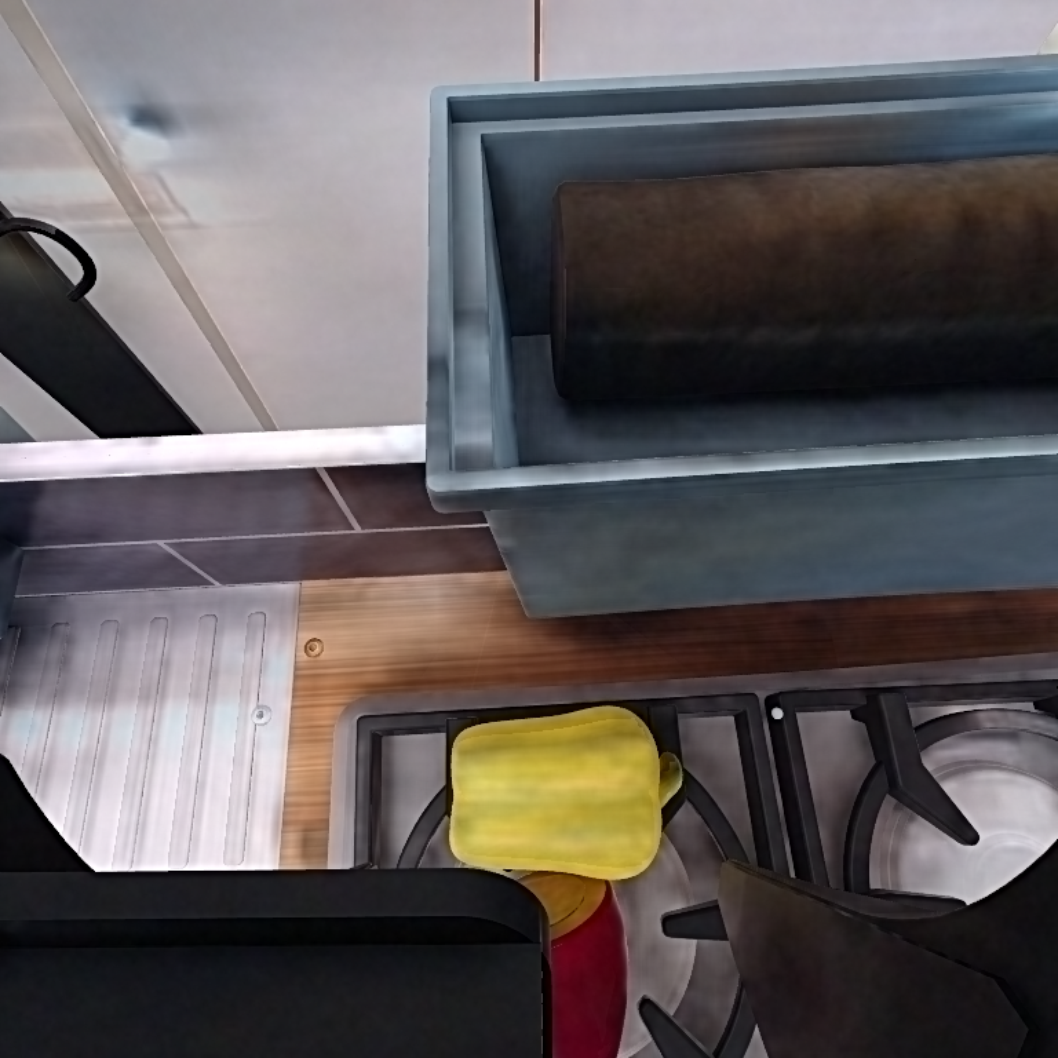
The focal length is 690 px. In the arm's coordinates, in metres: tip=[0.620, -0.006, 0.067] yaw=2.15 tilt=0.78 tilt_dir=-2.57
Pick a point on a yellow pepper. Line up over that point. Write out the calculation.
Yellow pepper: at (562, 772)
Spot straight below the gripper: (546, 868)
Gap right in the picture: about 0.004 m
Gap up in the picture: about 0.023 m
Picture right, in the arm's axes = (cos(yaw), sin(yaw)) = (cos(2.15), sin(2.15)) = (-0.547, 0.837)
Picture up, in the arm's axes = (-sin(yaw), cos(yaw)) = (-0.837, -0.547)
Move = gap right * picture right + gap up * picture up = 0.004 * (-0.547, 0.837) + 0.023 * (-0.837, -0.547) = (-0.021, -0.009) m
New position = tip + move = (0.620, -0.006) + (-0.021, -0.009) = (0.599, -0.015) m
Distance to move = sqrt((-0.021)^2 + (-0.009)^2) = 0.023 m
Lined up already (within 0.02 m)? 0.023 >= 0.02, so no
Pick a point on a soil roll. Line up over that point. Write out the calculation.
Soil roll: at (865, 309)
Spot straight below the gripper: (546, 868)
Gap right in the picture: about 0.069 m
Gap up in the picture: about 0.113 m
Picture right, in the arm's axes = (cos(yaw), sin(yaw)) = (cos(2.15), sin(2.15)) = (-0.547, 0.837)
Picture up, in the arm's axes = (-sin(yaw), cos(yaw)) = (-0.837, -0.547)
Move = gap right * picture right + gap up * picture up = 0.069 * (-0.547, 0.837) + 0.113 * (-0.837, -0.547) = (-0.132, -0.004) m
New position = tip + move = (0.620, -0.006) + (-0.132, -0.004) = (0.488, -0.010) m
Distance to move = sqrt((-0.132)^2 + (-0.004)^2) = 0.132 m
Lined up already (within 0.02 m)? 0.132 >= 0.02, so no
